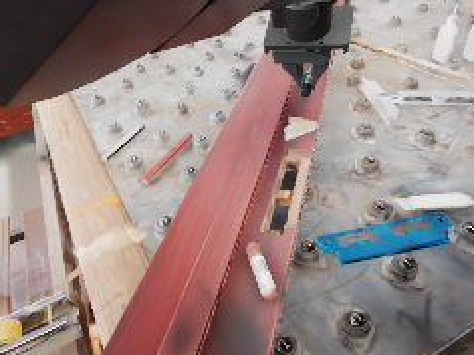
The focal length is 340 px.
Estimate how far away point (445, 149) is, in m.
0.45
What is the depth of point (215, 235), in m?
0.33
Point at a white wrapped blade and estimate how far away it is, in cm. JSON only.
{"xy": [413, 205], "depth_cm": 39.0}
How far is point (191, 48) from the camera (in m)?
0.81
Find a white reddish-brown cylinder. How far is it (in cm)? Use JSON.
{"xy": [270, 288], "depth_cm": 28.3}
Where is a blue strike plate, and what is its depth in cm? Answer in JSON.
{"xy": [429, 240], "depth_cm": 35.4}
